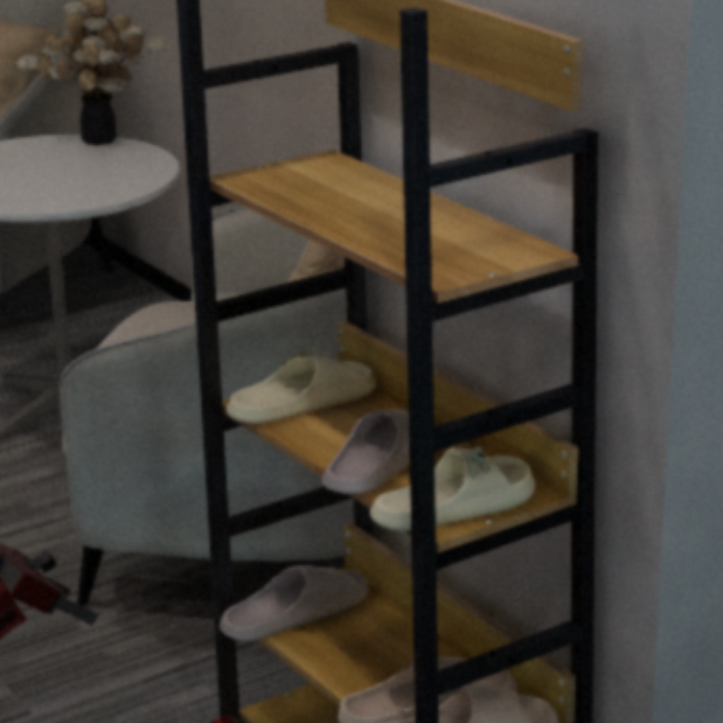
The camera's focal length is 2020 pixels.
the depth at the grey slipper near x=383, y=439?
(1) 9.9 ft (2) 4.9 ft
1
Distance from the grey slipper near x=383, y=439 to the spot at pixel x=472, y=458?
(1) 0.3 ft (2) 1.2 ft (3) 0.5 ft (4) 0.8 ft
4
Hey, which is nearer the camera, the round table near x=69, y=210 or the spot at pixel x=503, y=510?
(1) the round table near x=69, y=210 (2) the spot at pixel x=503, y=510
2
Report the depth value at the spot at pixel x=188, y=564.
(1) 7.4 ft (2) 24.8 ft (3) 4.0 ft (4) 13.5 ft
4
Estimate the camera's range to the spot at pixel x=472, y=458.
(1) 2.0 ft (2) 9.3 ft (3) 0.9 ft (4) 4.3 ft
2
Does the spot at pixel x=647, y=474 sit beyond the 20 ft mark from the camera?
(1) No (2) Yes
1
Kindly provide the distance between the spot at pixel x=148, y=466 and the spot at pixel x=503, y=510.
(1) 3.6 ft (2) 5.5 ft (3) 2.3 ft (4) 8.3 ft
1
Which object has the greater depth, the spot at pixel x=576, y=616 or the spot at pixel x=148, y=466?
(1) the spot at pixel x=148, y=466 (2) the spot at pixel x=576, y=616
1
